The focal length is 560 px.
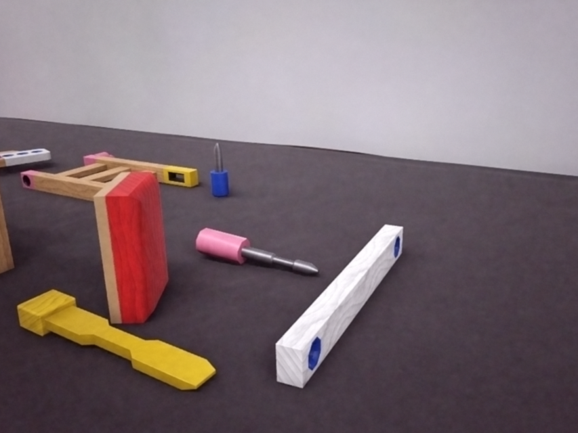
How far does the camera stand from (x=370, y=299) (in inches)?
13.04

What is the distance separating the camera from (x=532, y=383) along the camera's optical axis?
0.820ft

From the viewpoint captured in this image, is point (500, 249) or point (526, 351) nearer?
point (526, 351)

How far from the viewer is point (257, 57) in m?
0.76

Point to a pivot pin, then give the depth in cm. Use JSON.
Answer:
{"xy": [226, 241], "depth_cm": 38.0}

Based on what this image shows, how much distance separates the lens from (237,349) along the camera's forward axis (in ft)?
0.93

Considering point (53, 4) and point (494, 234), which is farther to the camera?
point (53, 4)

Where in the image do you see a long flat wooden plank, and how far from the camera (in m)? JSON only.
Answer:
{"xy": [26, 155], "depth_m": 0.654}

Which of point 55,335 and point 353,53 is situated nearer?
point 55,335

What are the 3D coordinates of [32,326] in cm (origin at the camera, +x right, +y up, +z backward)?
(-13.7, -5.9, -29.8)

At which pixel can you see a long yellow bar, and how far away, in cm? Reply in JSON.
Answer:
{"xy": [51, 310], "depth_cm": 29.9}

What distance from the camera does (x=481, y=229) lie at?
440mm

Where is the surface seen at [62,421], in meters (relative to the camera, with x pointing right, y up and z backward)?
(-0.095, -0.086, -0.234)

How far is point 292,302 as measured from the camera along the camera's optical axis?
0.33 m

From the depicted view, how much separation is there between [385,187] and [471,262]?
7.69 inches

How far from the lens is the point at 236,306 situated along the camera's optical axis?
326 millimetres

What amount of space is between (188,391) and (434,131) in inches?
19.74

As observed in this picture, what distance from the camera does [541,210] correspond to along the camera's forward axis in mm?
483

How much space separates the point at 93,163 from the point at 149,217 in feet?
1.21

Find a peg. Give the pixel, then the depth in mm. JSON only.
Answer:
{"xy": [217, 179], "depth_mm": 530}

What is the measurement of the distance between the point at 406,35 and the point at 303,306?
1.435 ft
